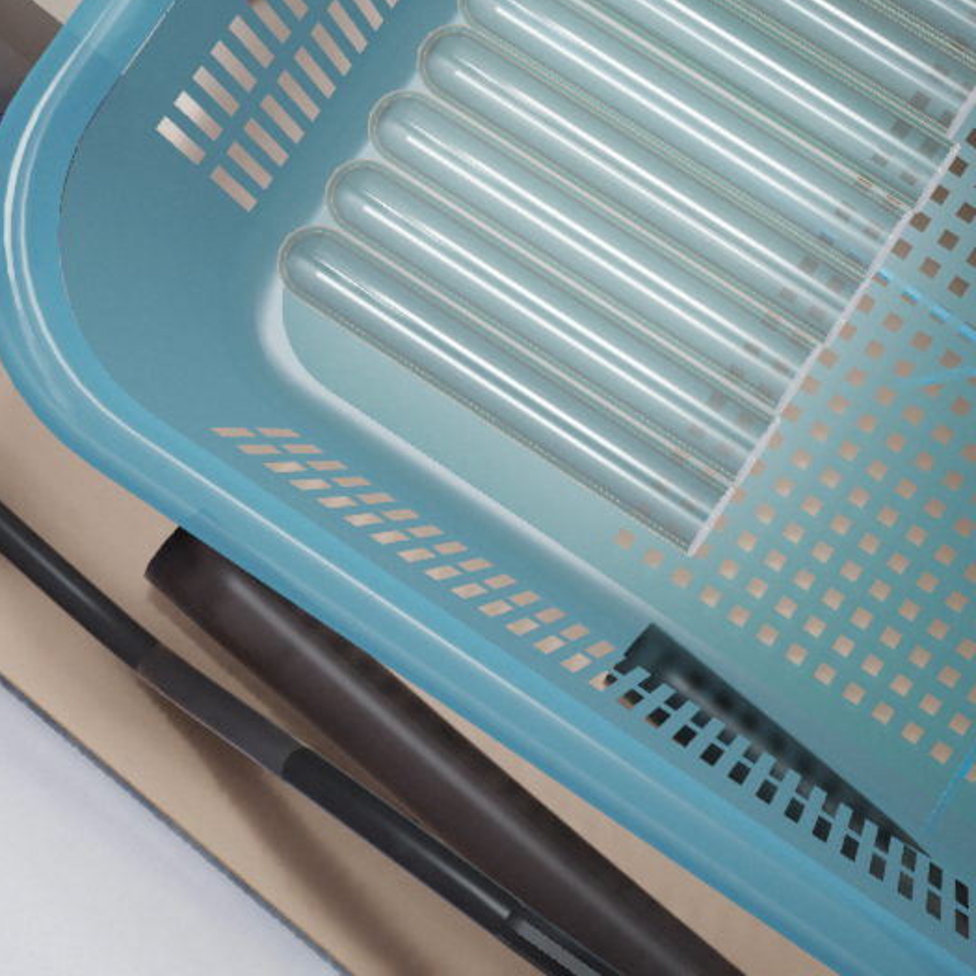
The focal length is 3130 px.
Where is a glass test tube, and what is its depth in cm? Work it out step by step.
Location: (707, 435)
Edge pixels: (331, 175), (760, 454)
Size in the image = sqrt((760 - 331)^2 + (454 - 175)^2) = 512 px
True size ≈ 7.5 cm
Distance = focal length * true size / size in the image = 3130 * 7.5 / 512 = 45.8 cm
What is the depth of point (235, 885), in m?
0.453
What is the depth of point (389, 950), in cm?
45.2
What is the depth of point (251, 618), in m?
0.450
